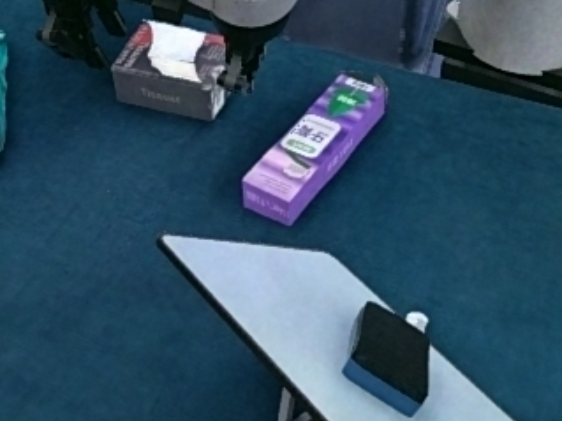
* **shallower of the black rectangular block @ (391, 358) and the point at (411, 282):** the black rectangular block @ (391, 358)
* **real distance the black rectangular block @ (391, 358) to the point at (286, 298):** 9.1 centimetres
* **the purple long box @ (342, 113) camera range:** 94.8 centimetres
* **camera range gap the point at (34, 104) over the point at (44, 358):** 21.8 centimetres
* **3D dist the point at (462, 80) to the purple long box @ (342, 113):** 18.8 centimetres
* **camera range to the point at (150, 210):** 91.1 centimetres
